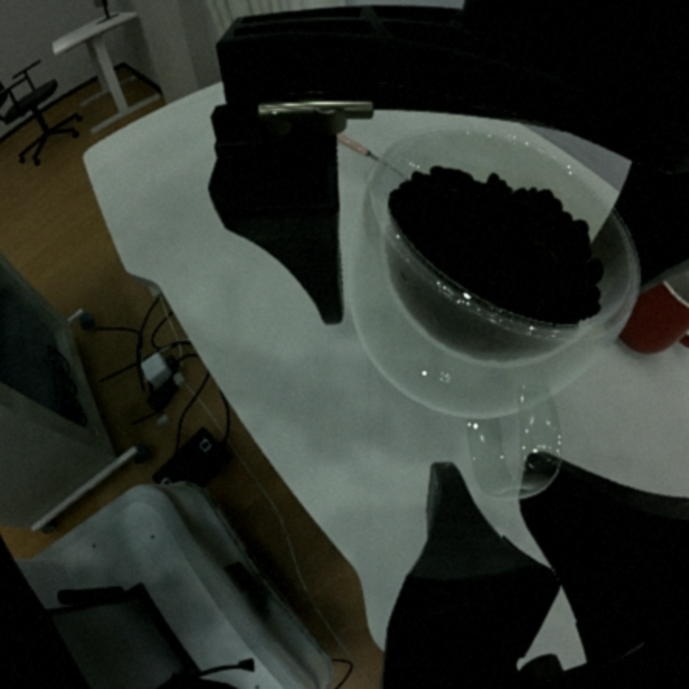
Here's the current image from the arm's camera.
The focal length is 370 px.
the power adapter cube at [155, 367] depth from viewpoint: 1021 mm
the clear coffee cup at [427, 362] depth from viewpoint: 97 mm
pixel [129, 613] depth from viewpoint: 411 mm
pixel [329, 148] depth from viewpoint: 64 mm
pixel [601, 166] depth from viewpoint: 428 mm
